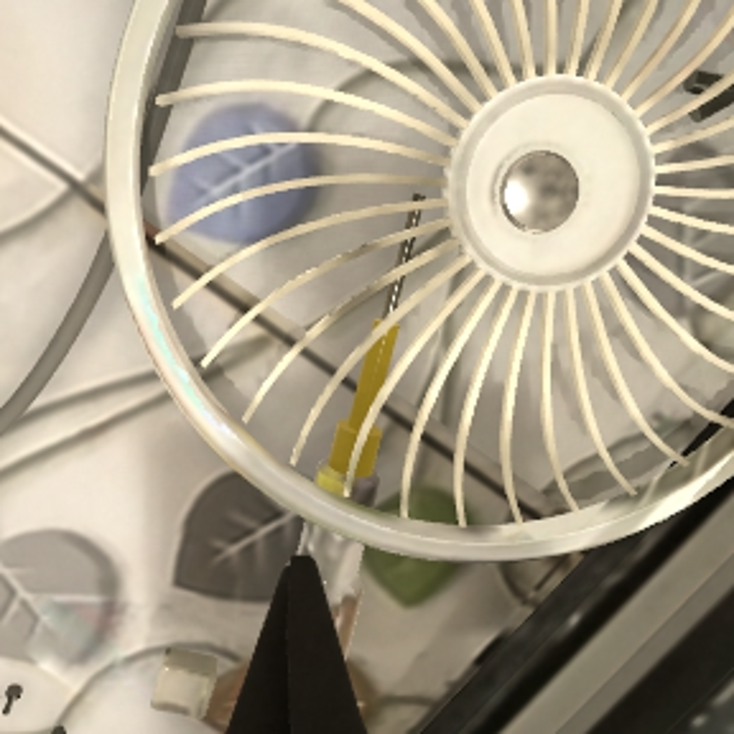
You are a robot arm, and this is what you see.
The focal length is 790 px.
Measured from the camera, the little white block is nine inches away.
